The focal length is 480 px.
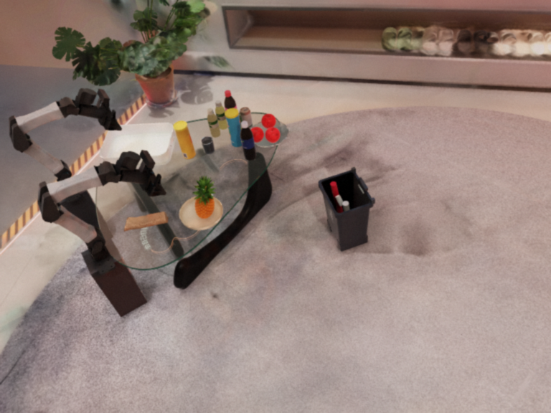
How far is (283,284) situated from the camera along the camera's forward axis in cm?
235.6

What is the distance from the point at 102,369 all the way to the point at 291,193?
4.340 feet

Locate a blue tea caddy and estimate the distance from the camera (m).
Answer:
(235, 125), 2.366 m

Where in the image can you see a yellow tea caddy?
(185, 137)

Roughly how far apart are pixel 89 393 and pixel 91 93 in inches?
51.70

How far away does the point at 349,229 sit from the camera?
2.319 metres

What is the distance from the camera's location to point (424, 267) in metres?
2.343

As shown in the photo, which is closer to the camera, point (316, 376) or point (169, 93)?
point (316, 376)

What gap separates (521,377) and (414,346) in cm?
43.0

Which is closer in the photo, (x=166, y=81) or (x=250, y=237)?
(x=250, y=237)

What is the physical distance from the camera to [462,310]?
2.175 meters

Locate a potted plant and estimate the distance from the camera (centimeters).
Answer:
(147, 64), 283.1 centimeters

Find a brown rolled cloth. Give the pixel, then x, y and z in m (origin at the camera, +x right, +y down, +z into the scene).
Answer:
(158, 219), at (-0.517, 0.059, 2.137)

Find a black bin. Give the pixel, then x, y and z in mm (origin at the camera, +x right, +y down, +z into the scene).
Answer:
[346, 214], at (326, 38, 2198)

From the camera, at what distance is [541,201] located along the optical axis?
2.538 meters

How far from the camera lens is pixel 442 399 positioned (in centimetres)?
193.2

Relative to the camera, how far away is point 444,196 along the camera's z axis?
2621mm

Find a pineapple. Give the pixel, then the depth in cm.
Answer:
(205, 200), 207.6 cm

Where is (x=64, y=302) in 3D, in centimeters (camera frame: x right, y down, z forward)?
(-105.3, 47.9, 241.1)

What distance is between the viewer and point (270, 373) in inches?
81.49

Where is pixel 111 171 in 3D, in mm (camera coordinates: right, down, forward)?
(-615, -131, 1809)

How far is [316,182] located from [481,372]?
1301 mm
